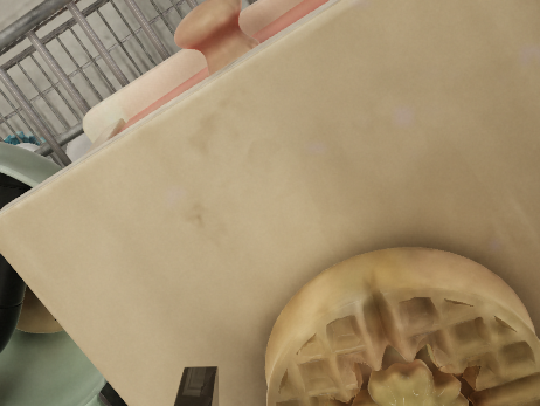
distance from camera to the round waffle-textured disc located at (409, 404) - 177 millimetres
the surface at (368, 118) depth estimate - 179 millimetres
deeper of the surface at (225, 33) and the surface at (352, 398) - the surface at (225, 33)
